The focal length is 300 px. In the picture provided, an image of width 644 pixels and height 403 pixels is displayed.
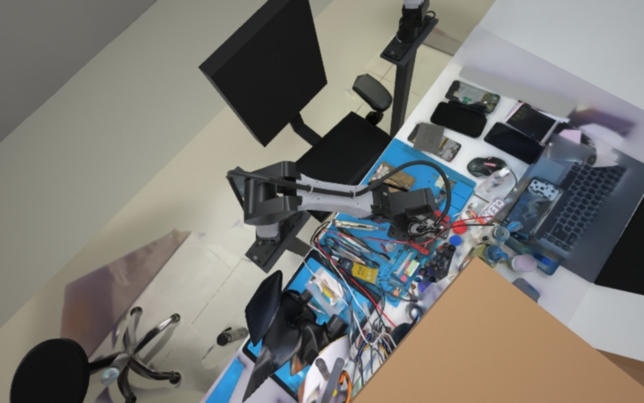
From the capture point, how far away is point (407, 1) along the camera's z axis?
2.925 ft

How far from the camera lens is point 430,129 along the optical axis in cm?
95.3

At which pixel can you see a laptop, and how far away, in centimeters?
(597, 228), 79.9 centimeters

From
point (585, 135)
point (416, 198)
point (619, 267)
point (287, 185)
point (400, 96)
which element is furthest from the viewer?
point (400, 96)

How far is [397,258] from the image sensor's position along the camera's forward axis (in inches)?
34.04

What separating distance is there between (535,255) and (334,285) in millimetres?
537

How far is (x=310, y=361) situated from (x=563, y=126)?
970mm

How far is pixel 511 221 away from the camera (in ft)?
2.708

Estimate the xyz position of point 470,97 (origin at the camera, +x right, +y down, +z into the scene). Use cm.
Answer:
(48.0, -33.4, 96.0)

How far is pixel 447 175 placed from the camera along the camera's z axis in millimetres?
911

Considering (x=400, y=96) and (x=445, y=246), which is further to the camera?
(x=400, y=96)

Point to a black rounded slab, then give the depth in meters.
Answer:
(451, 117), 0.952 meters

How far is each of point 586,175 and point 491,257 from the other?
0.389 meters

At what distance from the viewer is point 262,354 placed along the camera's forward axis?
67.0 cm

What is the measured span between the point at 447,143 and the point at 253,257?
2.288 feet

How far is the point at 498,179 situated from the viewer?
0.762 meters

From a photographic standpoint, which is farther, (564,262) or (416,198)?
(564,262)

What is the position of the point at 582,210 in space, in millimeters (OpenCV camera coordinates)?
(714, 24, 816)

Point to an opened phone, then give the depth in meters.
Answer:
(529, 202), 0.830 meters

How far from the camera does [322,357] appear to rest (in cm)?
68.3
